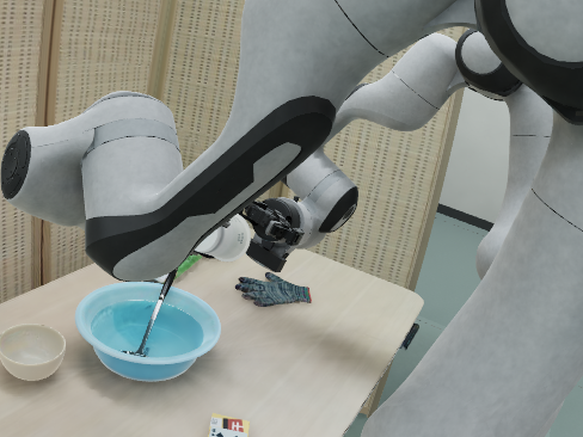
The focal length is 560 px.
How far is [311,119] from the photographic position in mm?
383

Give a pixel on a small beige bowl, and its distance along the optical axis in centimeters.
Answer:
(32, 340), 88.1 centimeters

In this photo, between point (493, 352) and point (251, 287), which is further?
point (251, 287)

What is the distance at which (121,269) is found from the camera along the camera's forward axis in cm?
45.5

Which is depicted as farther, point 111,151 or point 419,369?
point 111,151

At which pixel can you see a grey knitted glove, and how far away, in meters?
(267, 289), 1.292 meters

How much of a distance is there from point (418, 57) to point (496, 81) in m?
0.155

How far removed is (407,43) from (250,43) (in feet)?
0.366

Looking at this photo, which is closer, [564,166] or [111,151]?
[564,166]

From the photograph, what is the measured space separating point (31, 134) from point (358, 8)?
32.0cm

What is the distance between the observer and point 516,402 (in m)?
0.348

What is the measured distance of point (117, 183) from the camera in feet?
1.484

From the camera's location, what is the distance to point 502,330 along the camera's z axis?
0.361 metres

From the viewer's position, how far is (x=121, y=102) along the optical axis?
0.484 m

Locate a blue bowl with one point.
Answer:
[141, 355]

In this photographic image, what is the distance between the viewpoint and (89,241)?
451 millimetres

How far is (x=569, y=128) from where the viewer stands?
0.324m

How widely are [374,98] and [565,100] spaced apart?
687mm

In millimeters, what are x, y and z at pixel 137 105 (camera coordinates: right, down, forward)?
(-138, -104, 487)

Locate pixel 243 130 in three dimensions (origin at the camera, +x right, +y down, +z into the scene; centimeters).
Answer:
(-3.4, -6.2, 38.8)
